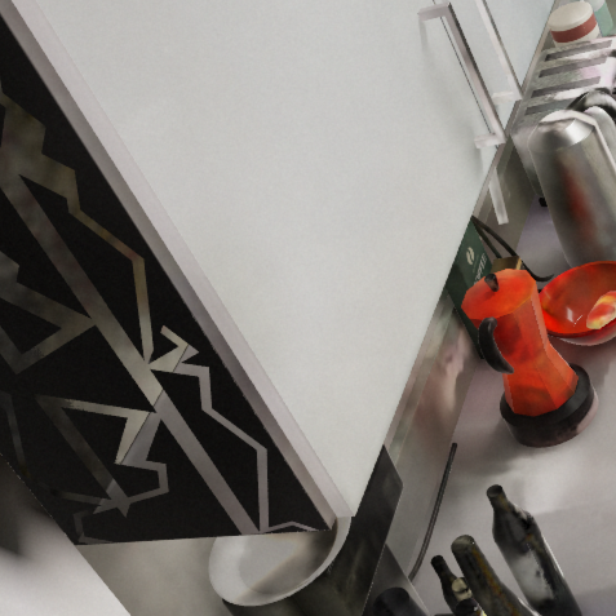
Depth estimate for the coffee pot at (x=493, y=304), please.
It's 1.69 m away.
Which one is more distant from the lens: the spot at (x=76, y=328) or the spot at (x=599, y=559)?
The spot at (x=599, y=559).
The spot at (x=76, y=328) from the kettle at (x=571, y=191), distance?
~0.93 m
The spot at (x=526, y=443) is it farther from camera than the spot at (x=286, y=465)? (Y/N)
Y
